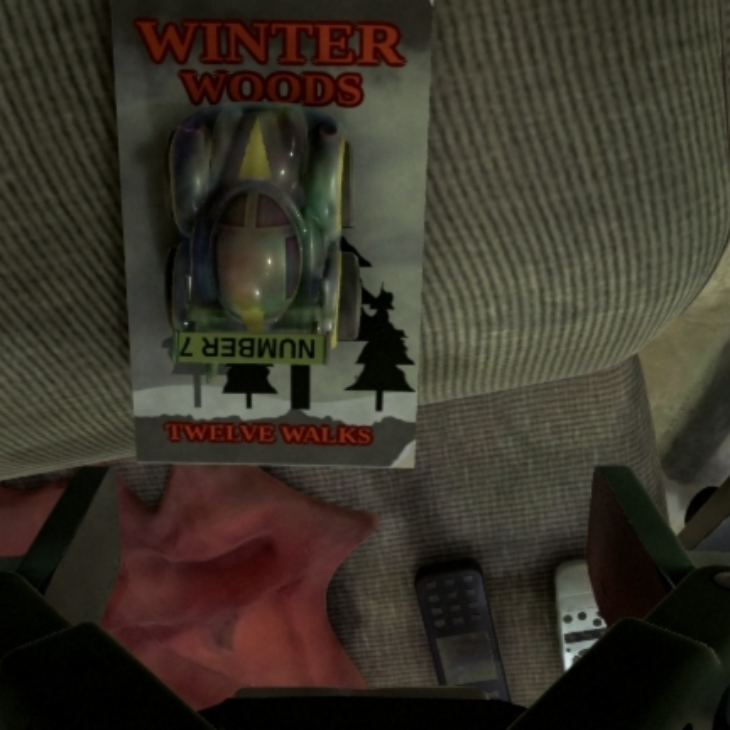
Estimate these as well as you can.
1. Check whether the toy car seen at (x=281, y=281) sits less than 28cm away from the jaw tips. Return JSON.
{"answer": true}
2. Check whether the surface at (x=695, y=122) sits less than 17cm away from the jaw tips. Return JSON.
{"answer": false}
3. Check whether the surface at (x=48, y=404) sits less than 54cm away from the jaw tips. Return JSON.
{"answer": true}
